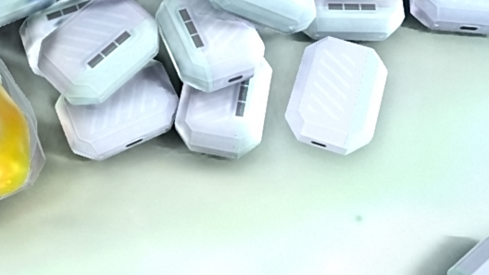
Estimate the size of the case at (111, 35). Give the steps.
True span ≈ 5.8 cm
Opposite edges: (54, 86), (143, 8)
Apparent span = √((143 − 54)² + (86 − 8)²) = 118 px
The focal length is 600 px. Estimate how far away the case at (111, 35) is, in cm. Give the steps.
Distance = focal length × true span ÷ apparent span = 600 × 5.8 ÷ 118 = 29.5 cm
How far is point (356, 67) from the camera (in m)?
0.30
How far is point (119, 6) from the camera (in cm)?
29.9
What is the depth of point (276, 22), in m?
0.29
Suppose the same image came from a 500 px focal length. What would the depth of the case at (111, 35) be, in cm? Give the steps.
Distance = focal length × true span ÷ apparent span = 500 × 5.8 ÷ 118 = 24.6 cm
